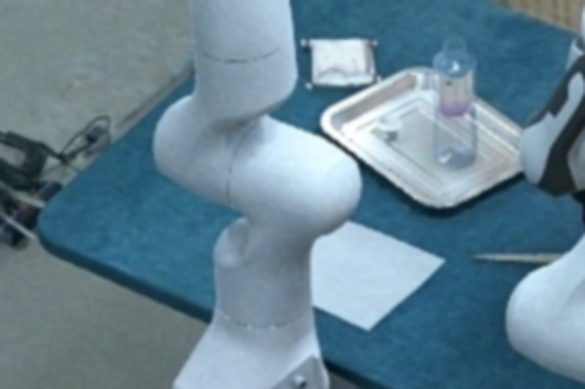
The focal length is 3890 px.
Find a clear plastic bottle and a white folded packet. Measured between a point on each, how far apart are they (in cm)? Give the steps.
Clear plastic bottle: pixel (454, 75), depth ≈ 478.9 cm
White folded packet: pixel (352, 67), depth ≈ 503.7 cm
Gap across the image ≈ 10.9 cm
Depth gap = 503.7 - 478.9 = 24.8 cm
Total distance = sqrt(gap across the image^2 + depth gap^2) = sqrt(10.9^2 + 24.8^2) = 27.1 cm
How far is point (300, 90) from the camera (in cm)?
504.4
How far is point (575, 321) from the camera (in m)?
4.055
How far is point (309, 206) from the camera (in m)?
4.281
